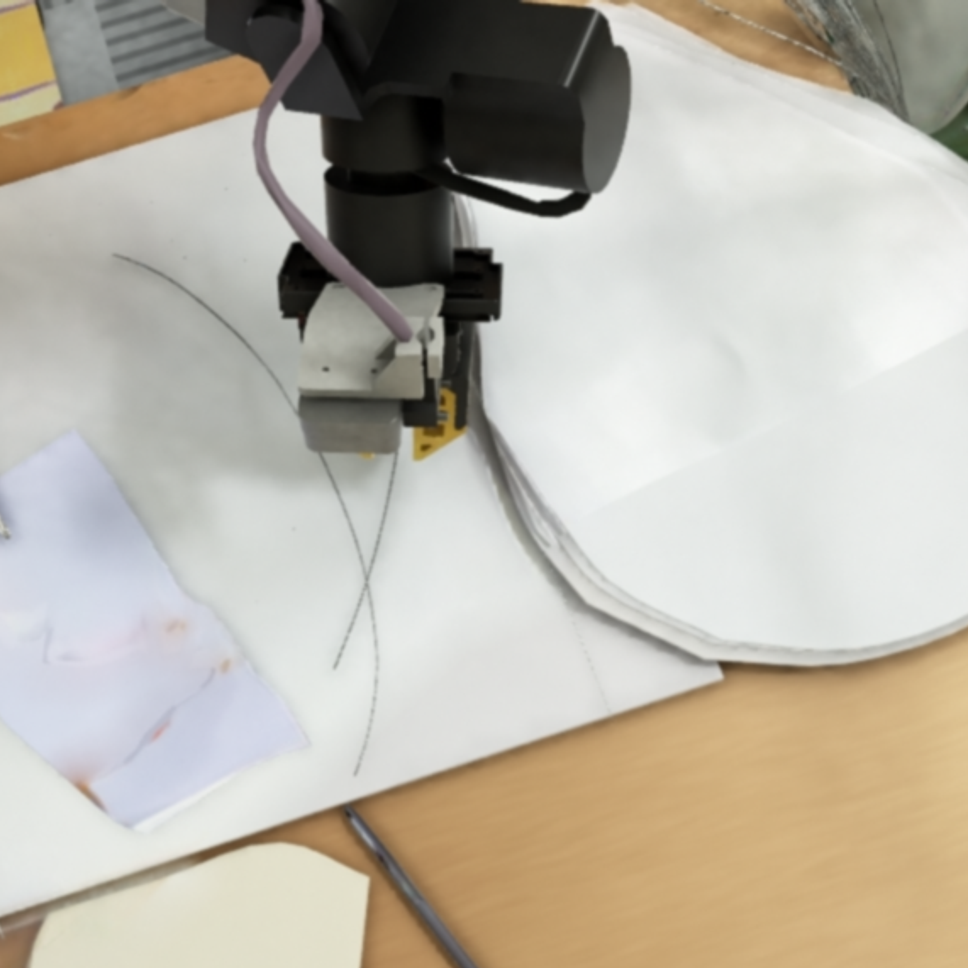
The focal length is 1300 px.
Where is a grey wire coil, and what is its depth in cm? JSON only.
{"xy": [889, 99], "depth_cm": 76.2}
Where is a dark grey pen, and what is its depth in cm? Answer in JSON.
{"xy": [400, 873], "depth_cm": 61.6}
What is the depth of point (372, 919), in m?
0.62
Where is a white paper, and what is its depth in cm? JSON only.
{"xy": [70, 578], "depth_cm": 67.2}
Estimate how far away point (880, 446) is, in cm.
65.8
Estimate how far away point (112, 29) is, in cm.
113.1
